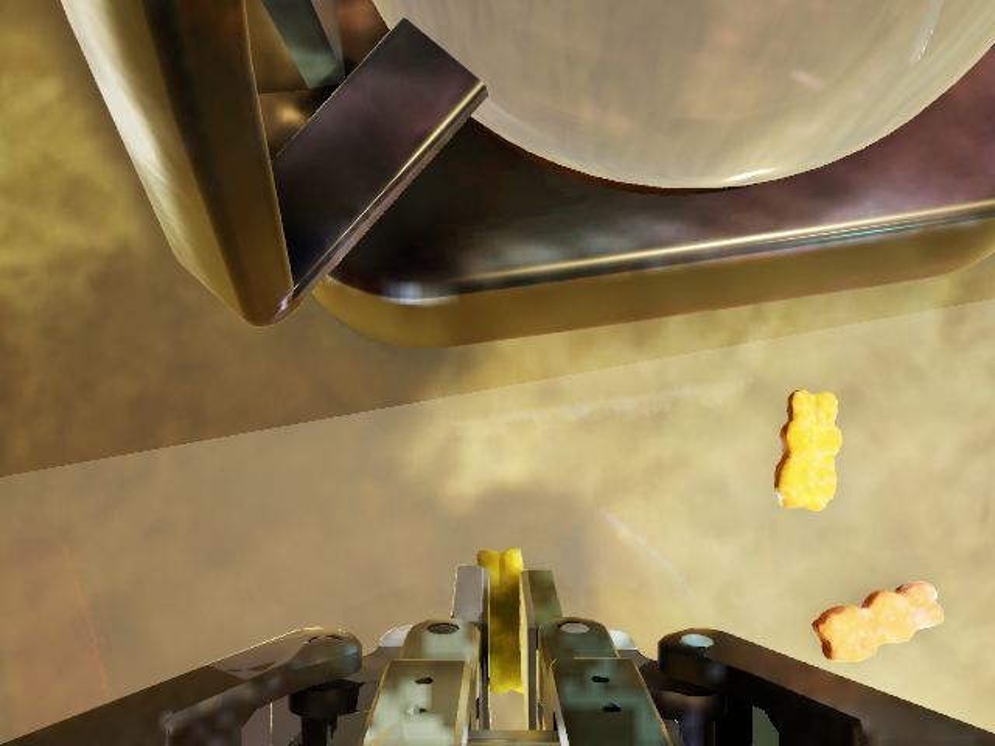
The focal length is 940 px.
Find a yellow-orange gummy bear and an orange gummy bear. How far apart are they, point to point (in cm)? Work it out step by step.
Yellow-orange gummy bear: pixel (815, 484), depth ~ 22.5 cm
Orange gummy bear: pixel (890, 620), depth ~ 21.8 cm
Difference in the image plane ~ 3.5 cm
Depth difference = 22.5 - 21.8 = 0.7 cm
Total distance = sqrt(difference in the image plane**2 + depth difference**2) = sqrt(3.5**2 + 0.7**2) = 3.6 cm
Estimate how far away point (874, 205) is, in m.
0.200
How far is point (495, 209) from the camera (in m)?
0.202
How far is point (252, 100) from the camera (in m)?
0.107
